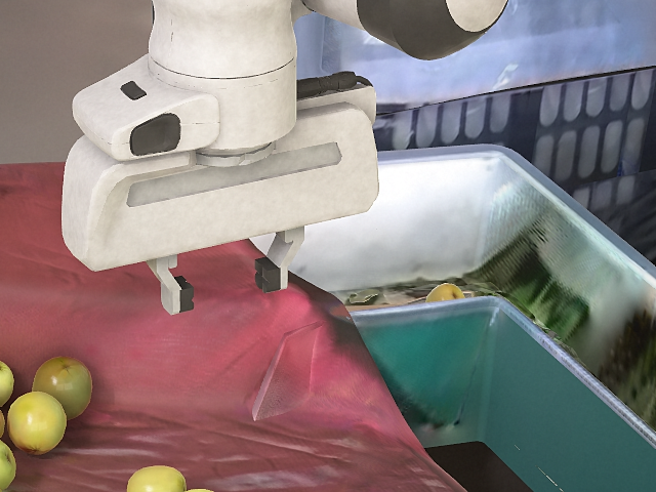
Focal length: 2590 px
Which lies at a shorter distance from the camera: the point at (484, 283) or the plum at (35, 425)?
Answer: plum at (35, 425)
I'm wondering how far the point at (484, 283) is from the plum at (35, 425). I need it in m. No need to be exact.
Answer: 0.5
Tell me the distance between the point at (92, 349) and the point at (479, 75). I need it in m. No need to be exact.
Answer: 0.5
